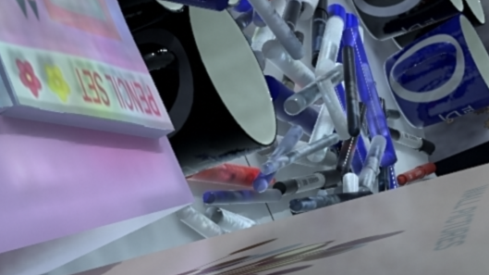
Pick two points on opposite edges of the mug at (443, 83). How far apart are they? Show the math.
Physical span ~ 8.5 cm
Edges: (422, 36), (459, 116)
Span in the image = sqrt((459 - 422)**2 + (116 - 36)**2) = 88 px
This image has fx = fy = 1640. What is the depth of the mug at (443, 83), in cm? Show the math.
Distance from the camera = focal length * physical span / span in the image = 1640 * 8.5 / 88 = 158.4 cm
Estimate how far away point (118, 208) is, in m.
0.650
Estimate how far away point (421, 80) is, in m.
1.566
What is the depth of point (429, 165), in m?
1.548
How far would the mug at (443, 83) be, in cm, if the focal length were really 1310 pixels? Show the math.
Distance from the camera = focal length * physical span / span in the image = 1310 * 8.5 / 88 = 126.5 cm
